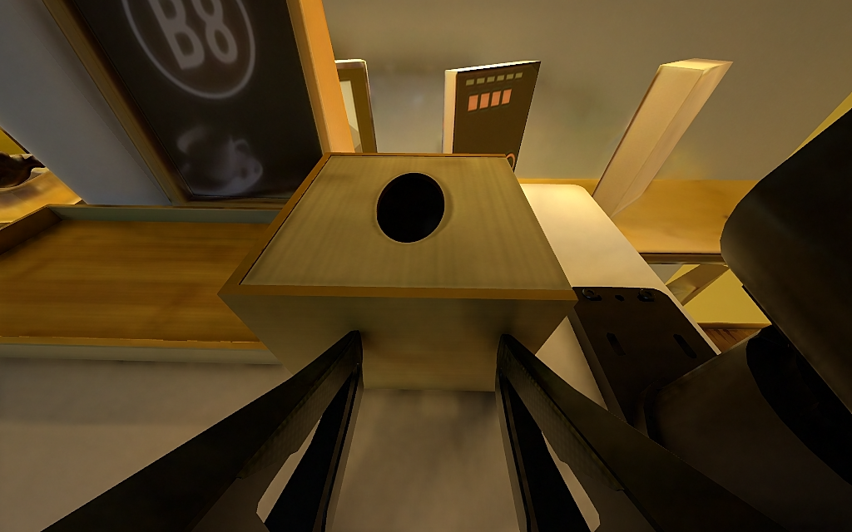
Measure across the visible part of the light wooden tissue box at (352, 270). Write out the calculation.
True size: about 11.6 cm
Endpoints: (235, 269), (564, 273)
Size in pixels = sqrt((564 - 235)^2 + (273 - 269)^2) = 329 px
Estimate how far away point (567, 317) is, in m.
0.177
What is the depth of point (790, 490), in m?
0.072
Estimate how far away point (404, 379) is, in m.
0.133
